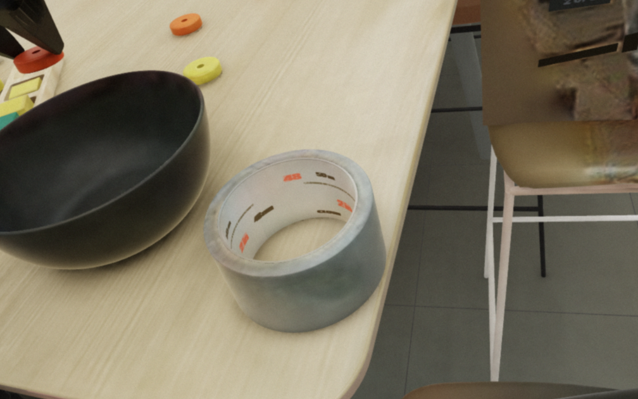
how far away is the yellow ring at pixel (199, 67) from the camera in this shot roughly 21 in
Please tell me the depth of the black bowl at pixel (55, 204) as seen from the camera. roughly 16 in
Tell me the depth offset from the tape roll at pixel (257, 201) to the seat at pixel (583, 160). roughly 14 in
How far does the camera sit from the orange ring at pixel (184, 24)? roughly 24 in
